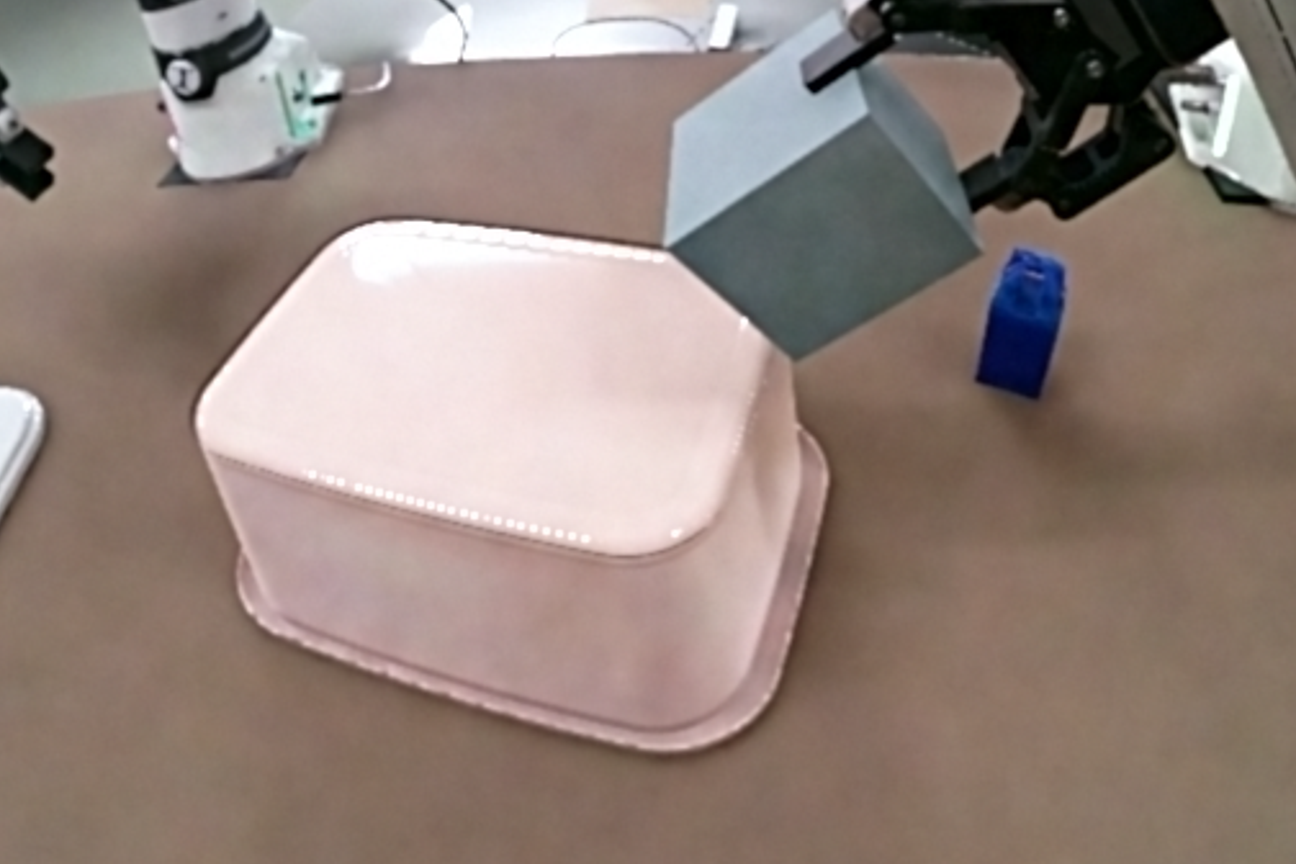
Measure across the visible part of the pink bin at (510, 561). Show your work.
Physical span ≈ 34.0 cm
Edge pixels: (206, 382), (814, 542)
Span in pixels = sqrt((814 - 206)^2 + (542 - 382)^2) = 629 px
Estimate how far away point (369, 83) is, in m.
1.025
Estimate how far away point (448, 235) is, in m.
0.525
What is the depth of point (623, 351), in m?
0.442
